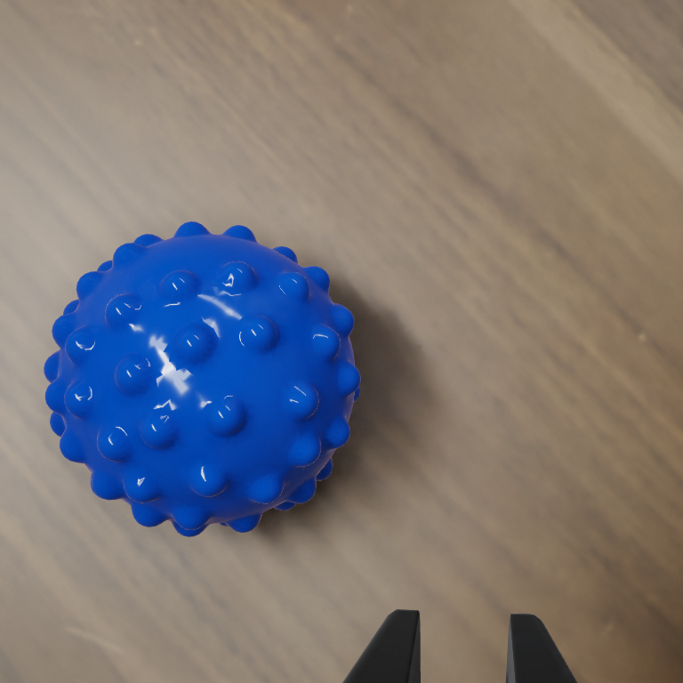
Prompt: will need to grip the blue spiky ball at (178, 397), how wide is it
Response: ~58mm.

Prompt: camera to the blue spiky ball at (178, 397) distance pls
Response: ~165mm.

